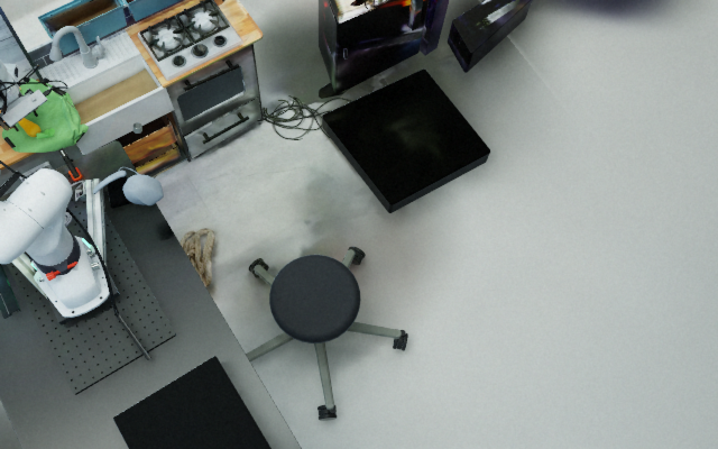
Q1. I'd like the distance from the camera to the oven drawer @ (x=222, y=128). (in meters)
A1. 3.04 m

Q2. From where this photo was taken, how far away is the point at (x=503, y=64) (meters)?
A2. 3.36 m

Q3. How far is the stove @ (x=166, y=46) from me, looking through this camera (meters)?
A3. 2.62 m

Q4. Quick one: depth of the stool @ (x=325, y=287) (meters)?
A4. 2.50 m

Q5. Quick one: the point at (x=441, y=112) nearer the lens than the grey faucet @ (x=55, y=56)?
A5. No

